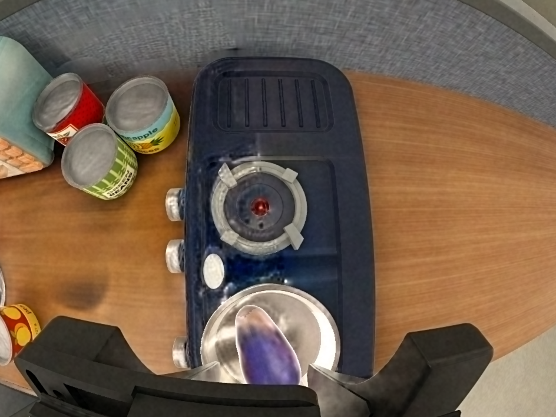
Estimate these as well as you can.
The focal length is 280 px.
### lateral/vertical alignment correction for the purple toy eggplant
4 millimetres to the left and 1 millimetre up

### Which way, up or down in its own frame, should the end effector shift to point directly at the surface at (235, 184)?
up

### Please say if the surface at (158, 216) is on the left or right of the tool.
left

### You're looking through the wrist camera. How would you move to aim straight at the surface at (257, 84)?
9 millimetres to the left and 170 millimetres up

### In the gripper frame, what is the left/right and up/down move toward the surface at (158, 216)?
107 millimetres to the left and 46 millimetres up

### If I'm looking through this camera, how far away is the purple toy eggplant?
about 164 millimetres

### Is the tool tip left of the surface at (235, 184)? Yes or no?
no

